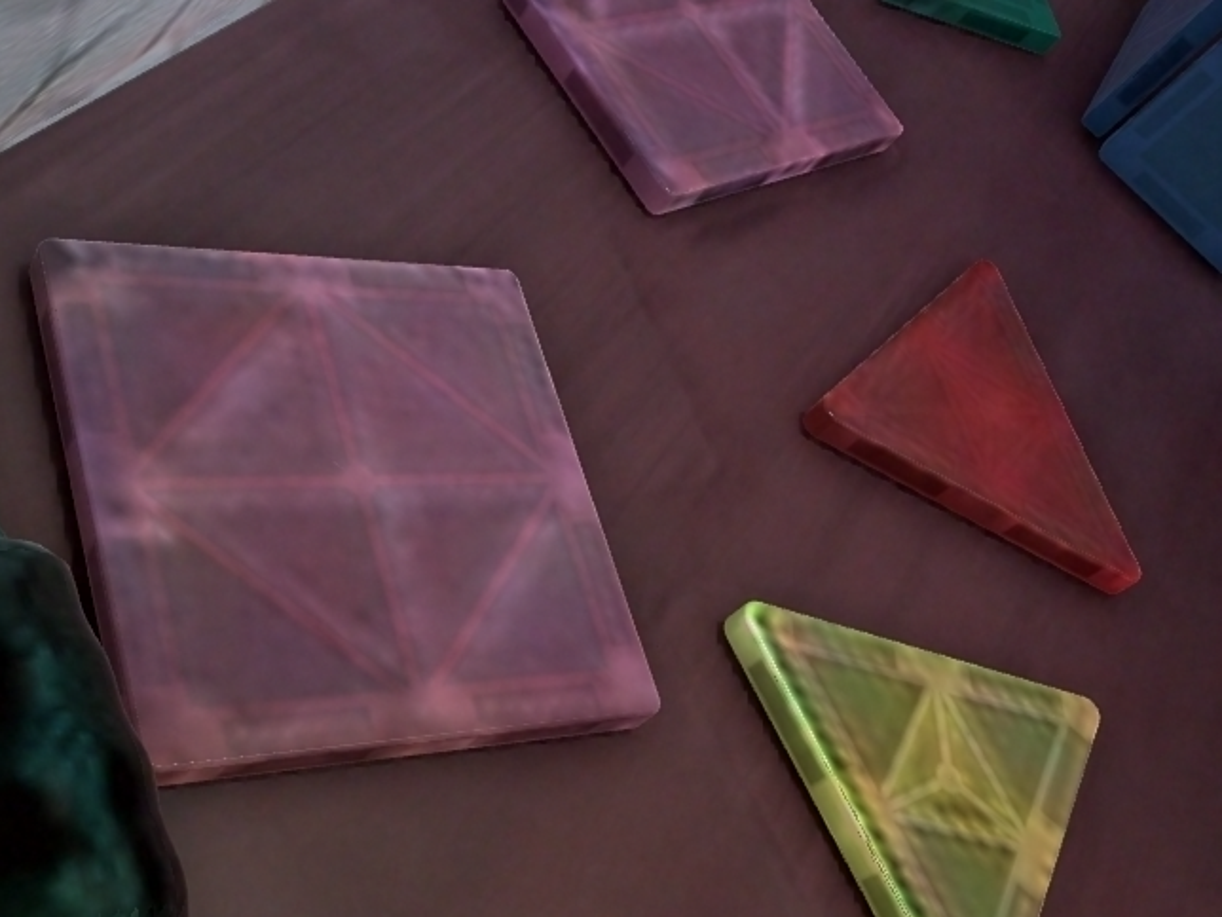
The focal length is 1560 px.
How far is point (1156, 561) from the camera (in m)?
0.298
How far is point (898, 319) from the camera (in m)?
0.295
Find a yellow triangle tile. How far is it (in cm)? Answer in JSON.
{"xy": [881, 720], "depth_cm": 23.4}
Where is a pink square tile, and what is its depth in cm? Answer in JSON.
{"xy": [260, 420], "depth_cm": 20.6}
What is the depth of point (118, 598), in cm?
18.4
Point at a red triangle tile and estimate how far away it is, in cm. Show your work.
Position in the image: (989, 430)
Edge pixels: (892, 337), (1117, 593)
Size in the image = √((1117 − 892)² + (593 − 337)²) = 341 px
Real size ≈ 6.2 cm
Distance = focal length × real size / size in the image = 1560 × 6.2 / 341 = 28.4 cm
